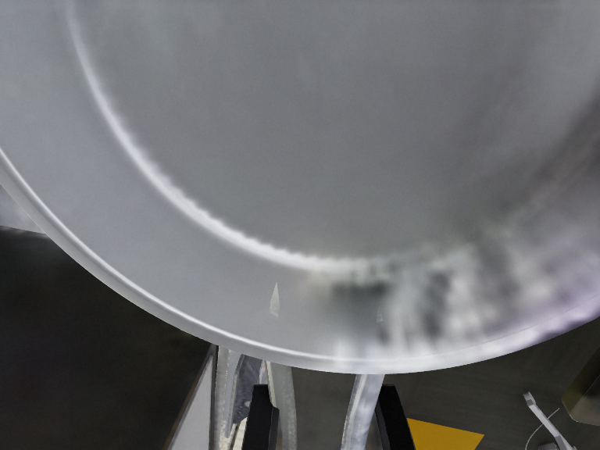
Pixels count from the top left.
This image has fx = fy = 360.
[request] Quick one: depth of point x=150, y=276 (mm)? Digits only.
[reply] 73
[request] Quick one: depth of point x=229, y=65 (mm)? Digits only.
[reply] 72
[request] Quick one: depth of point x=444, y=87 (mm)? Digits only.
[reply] 69
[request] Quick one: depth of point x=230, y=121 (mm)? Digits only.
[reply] 77
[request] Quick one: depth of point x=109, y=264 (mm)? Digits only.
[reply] 69
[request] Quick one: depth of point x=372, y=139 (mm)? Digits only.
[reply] 76
